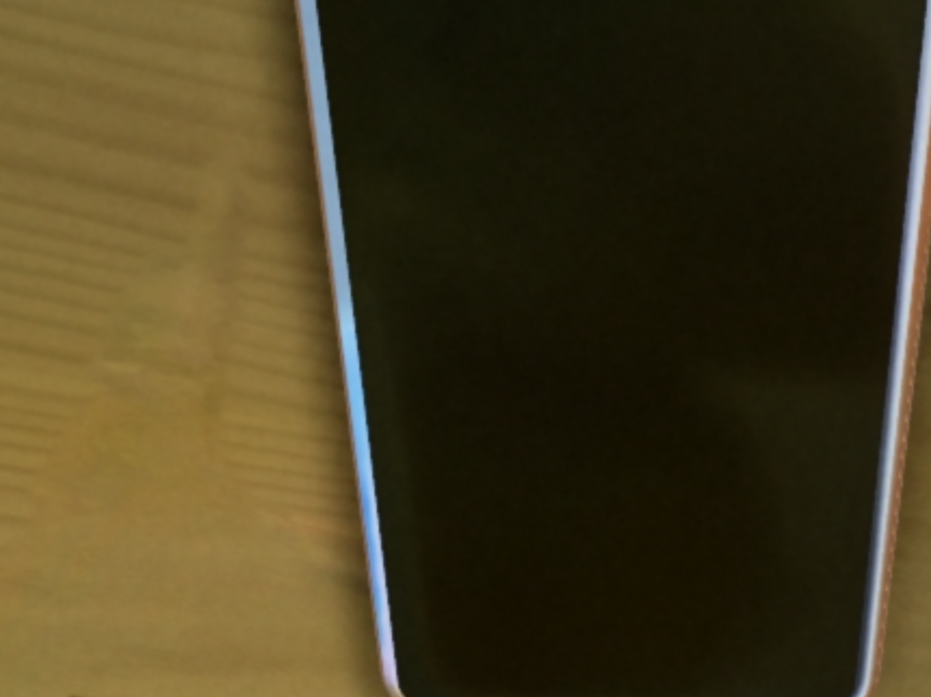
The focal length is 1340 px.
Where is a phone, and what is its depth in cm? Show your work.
Pixel: (531, 312)
Opposite edges: (329, 274), (926, 274)
Size in pixels = 926 - 329 = 597 px
Physical size ≈ 8.0 cm
Distance = focal length · physical size / size in pixels = 1340 · 8.0 / 597 = 18.0 cm
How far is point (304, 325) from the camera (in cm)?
19.5
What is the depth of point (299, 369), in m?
0.199
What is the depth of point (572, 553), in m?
0.203
